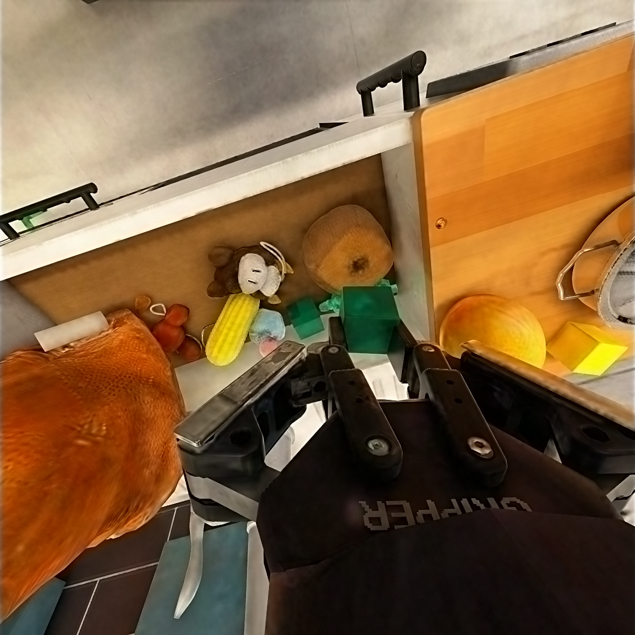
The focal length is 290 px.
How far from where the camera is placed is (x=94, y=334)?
9.83 inches

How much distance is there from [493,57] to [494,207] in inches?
26.74

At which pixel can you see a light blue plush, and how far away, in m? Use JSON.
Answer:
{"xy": [271, 323], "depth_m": 0.279}

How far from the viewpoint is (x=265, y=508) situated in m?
0.067

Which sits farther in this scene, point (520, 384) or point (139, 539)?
point (139, 539)

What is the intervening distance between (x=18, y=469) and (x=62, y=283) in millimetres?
157

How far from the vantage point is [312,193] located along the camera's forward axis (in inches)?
9.40

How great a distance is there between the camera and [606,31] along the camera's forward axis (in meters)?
0.226

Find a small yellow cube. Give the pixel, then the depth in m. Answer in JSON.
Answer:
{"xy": [590, 355], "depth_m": 0.218}

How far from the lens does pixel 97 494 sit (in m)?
0.165

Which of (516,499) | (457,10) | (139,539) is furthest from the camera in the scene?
(457,10)

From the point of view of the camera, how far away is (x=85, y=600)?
267 millimetres

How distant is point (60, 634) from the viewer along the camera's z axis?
251 millimetres

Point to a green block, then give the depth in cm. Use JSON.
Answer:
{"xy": [365, 333], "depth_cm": 15.6}

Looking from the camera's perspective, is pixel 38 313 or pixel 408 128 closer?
pixel 408 128

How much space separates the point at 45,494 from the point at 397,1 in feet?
2.707

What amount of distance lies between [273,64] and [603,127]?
608 millimetres

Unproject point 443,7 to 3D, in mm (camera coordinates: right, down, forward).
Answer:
(237, -583, 547)

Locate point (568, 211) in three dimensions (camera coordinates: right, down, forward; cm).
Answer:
(15.8, -6.7, 18.3)

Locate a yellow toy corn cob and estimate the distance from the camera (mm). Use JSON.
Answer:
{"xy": [230, 326], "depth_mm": 274}

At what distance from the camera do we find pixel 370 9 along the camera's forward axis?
1.760 feet
